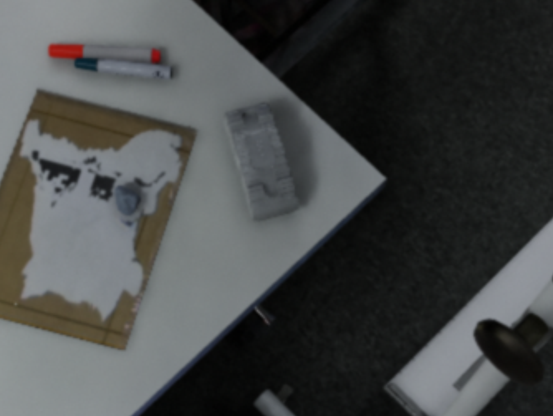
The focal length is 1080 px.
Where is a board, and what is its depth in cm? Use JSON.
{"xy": [73, 280], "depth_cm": 127.3}
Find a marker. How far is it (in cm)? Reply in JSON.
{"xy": [123, 68], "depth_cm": 134.5}
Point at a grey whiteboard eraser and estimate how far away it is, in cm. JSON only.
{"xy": [247, 136], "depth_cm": 128.0}
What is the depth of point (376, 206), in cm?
209.7
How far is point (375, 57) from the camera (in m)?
2.197
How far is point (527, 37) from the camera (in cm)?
221.8
